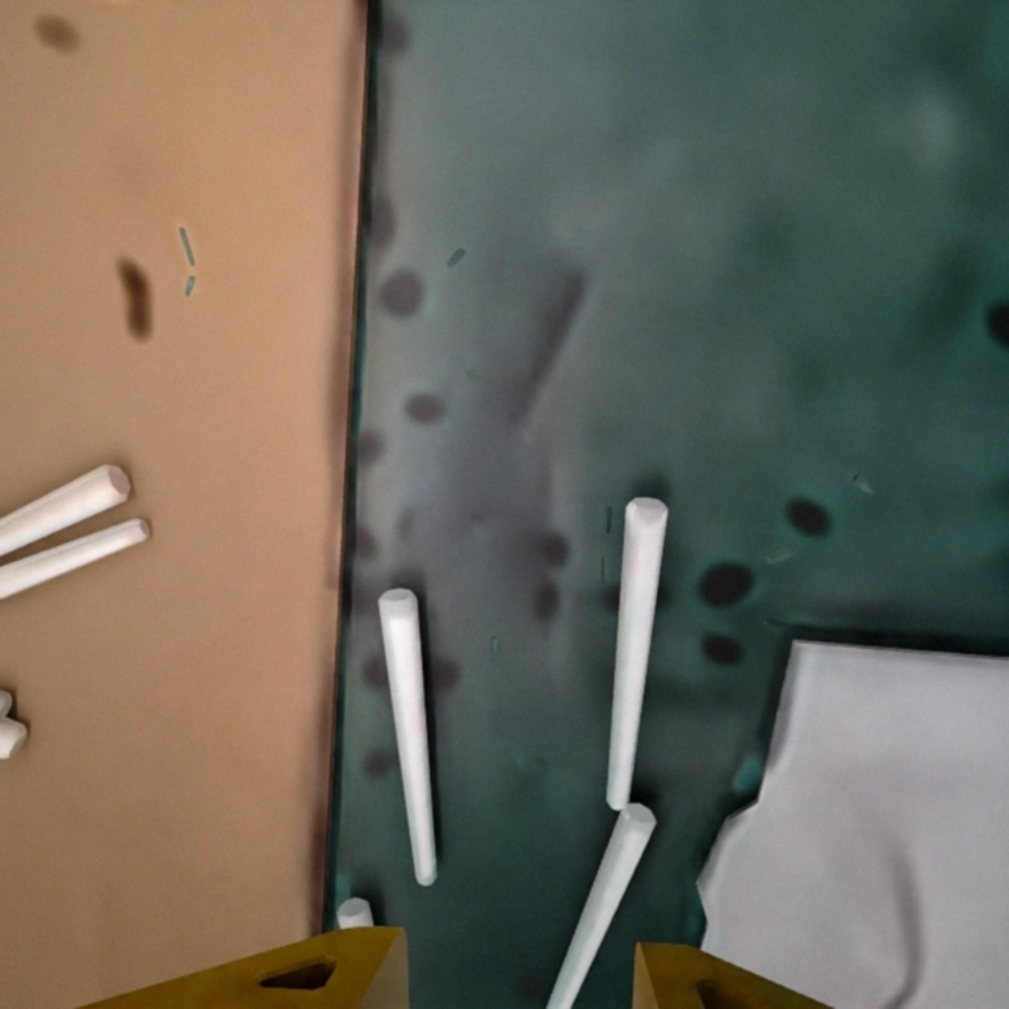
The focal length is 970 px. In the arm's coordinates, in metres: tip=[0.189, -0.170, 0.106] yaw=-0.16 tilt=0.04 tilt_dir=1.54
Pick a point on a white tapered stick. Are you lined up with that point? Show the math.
White tapered stick: pixel (645, 543)
Where the gripper would land: (540, 657)
Gap right in the image: about 0.015 m
Gap up in the image: about 0.023 m
Image right, in the arm's axes = (cos(yaw), sin(yaw)) = (cos(-0.16), sin(-0.16)) = (0.987, -0.159)
Image up, in the arm's axes = (-sin(yaw), cos(yaw)) = (0.159, 0.987)
Move = gap right * image right + gap up * image up = 0.015 * (0.987, -0.159) + 0.023 * (0.159, 0.987) = (0.018, 0.020) m
Target = tip + move = (0.189, -0.170) + (0.018, 0.020) = (0.207, -0.150) m
Length of the move = sqrt(0.018^2 + 0.020^2) = 0.027 m
Lined up (within 0.02 m)? 0.027 >= 0.02, so no
